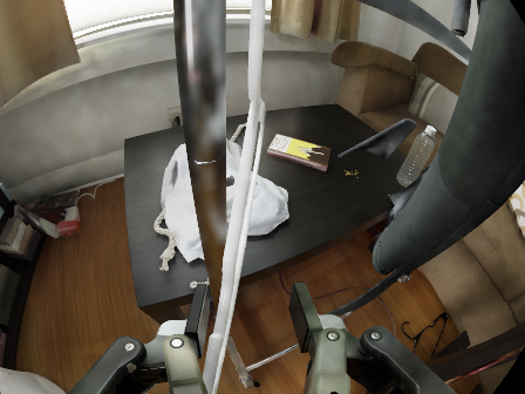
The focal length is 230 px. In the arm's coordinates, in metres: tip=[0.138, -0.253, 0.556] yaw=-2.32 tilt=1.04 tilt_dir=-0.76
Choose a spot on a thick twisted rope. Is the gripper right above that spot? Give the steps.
Thick twisted rope: pixel (164, 231)
Spot straight below the gripper: (234, 354)
Offset right in the image ~ -0.141 m
Offset up in the image ~ 0.198 m
Image right, in the arm's axes = (cos(yaw), sin(yaw)) = (cos(-2.32), sin(-2.32)) = (-0.681, -0.732)
Image up, in the arm's axes = (-sin(yaw), cos(yaw)) = (0.732, -0.681)
Move = offset right * image right + offset up * image up = -0.141 * (-0.681, -0.732) + 0.198 * (0.732, -0.681) = (0.241, -0.032) m
Goal = tip + move = (0.138, -0.253) + (0.241, -0.032) = (0.379, -0.285) m
Distance to move = sqrt(0.241**2 + (-0.032)**2) = 0.243 m
Lined up (within 0.02 m)? 0.243 >= 0.02, so no
